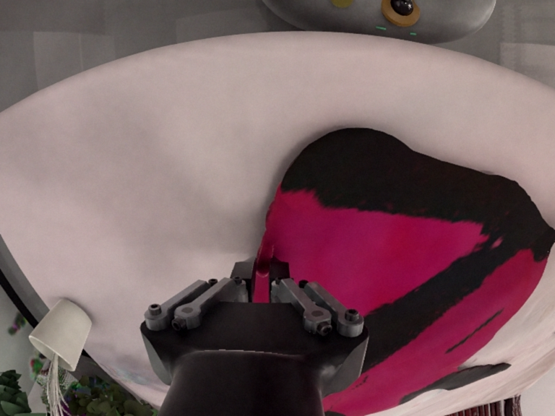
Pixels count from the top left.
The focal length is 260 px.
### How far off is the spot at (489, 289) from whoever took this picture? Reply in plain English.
I'd estimate 24.0 cm.

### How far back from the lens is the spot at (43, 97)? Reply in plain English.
14.8 cm.

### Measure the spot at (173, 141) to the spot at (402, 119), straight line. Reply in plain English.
The distance is about 16.5 cm.

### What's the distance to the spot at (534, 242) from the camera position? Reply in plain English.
Looks like 20.4 cm.

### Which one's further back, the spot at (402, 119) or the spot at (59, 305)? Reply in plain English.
The spot at (59, 305) is further away.

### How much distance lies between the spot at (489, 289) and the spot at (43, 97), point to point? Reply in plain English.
Looks like 53.1 cm.

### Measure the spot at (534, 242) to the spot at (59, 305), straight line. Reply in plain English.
roughly 65.1 cm

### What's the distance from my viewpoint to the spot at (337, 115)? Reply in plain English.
The spot at (337, 115) sits about 16.3 cm away.

